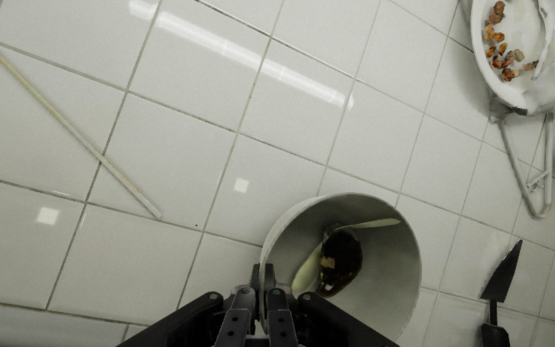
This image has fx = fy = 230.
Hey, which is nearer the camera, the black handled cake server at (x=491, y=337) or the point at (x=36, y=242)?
The point at (x=36, y=242).

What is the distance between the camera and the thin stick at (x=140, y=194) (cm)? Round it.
22 centimetres.

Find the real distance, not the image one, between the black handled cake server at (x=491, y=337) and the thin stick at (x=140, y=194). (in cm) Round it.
49 centimetres.

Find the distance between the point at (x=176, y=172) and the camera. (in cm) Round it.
23 centimetres.

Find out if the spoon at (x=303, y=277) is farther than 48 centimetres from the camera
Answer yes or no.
No.

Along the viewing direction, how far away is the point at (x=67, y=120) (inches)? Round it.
8 inches.

